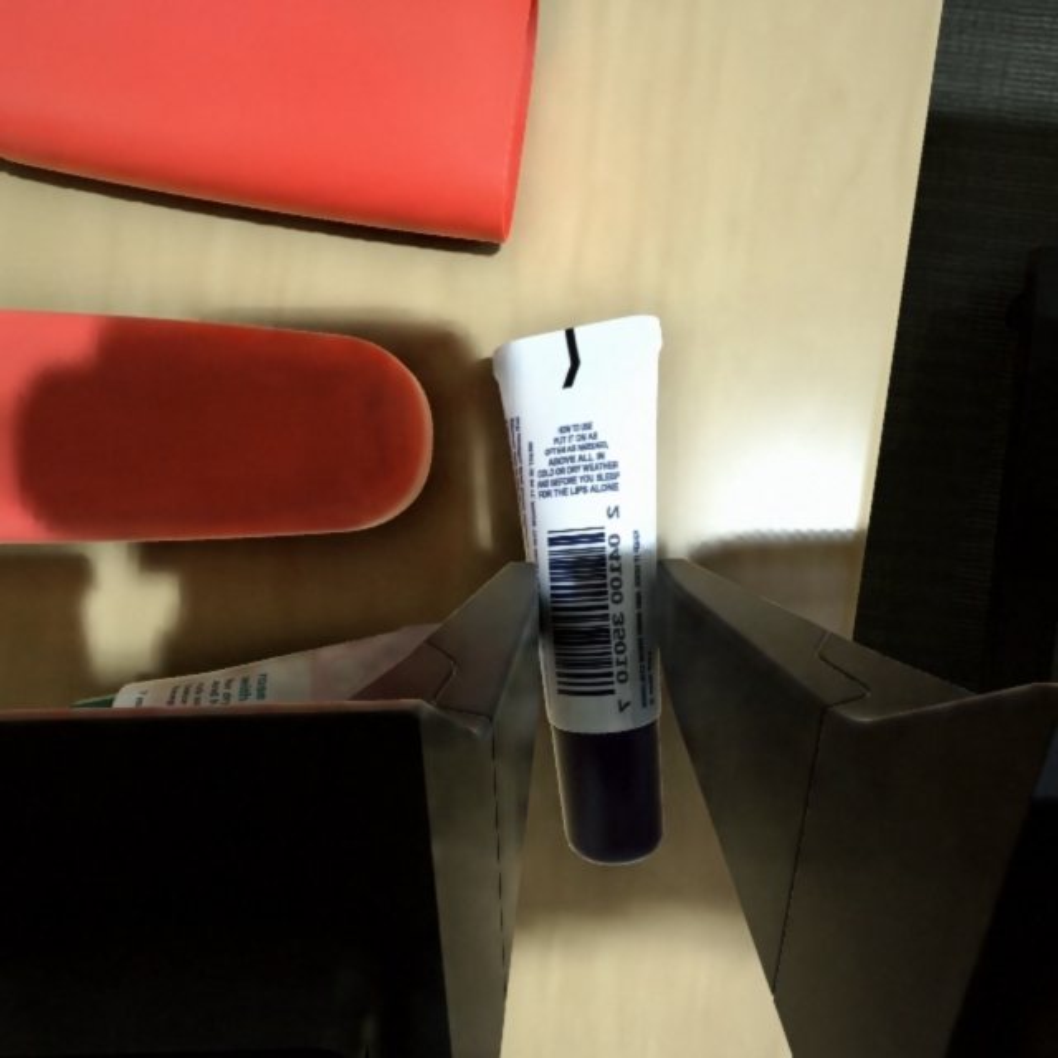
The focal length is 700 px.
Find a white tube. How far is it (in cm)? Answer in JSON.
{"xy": [597, 448], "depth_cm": 10.7}
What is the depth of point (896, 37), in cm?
13.0
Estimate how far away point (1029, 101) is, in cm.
85.7
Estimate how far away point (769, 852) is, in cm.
7.2
